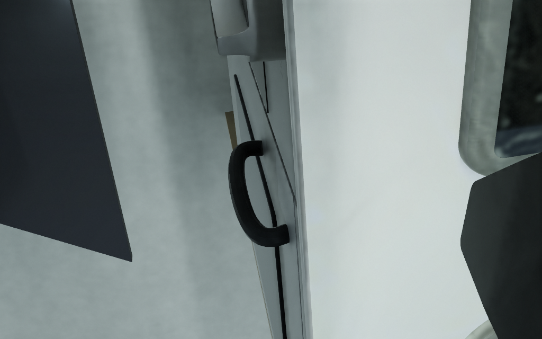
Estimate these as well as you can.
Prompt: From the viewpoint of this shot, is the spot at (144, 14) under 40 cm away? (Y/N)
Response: N.

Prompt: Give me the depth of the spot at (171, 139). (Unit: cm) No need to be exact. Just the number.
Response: 92

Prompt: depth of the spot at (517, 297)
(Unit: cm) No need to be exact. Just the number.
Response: 7

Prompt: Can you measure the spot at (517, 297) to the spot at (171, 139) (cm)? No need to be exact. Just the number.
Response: 87

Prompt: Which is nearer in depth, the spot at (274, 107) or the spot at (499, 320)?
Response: spot at (499, 320)

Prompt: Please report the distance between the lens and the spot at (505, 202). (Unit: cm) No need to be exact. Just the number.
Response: 8

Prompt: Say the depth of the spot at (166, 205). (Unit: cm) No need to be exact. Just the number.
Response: 98

